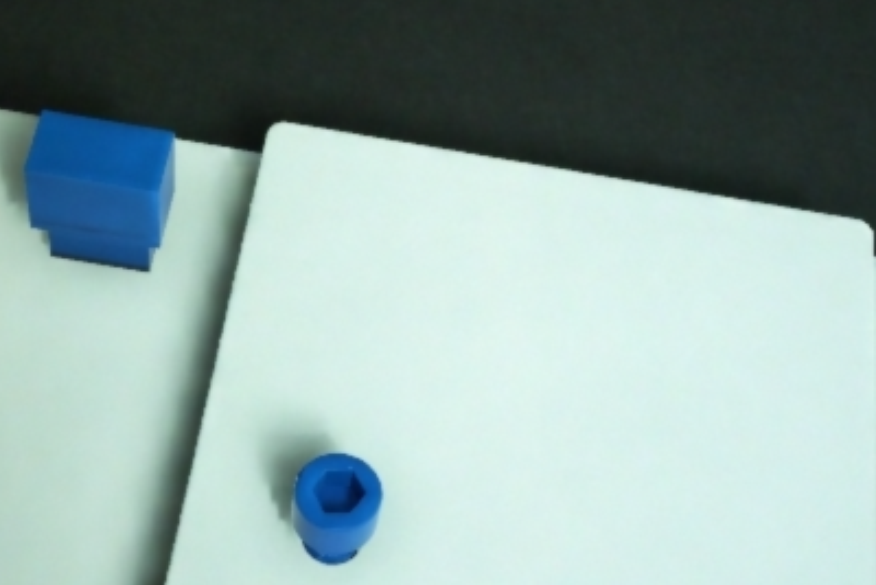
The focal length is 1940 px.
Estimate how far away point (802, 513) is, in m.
0.302
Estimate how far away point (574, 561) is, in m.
0.291
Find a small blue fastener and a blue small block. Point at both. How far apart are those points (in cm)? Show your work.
Small blue fastener: at (333, 494), depth ≈ 28.1 cm
Blue small block: at (84, 189), depth ≈ 30.4 cm
Offset in the image plane ≈ 6.1 cm
Depth offset = 30.4 − 28.1 = 2.3 cm
Distance = √(offset in the image plane² + depth offset²) = √(6.1² + 2.3²) = 6.5 cm
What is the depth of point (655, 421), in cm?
30.7
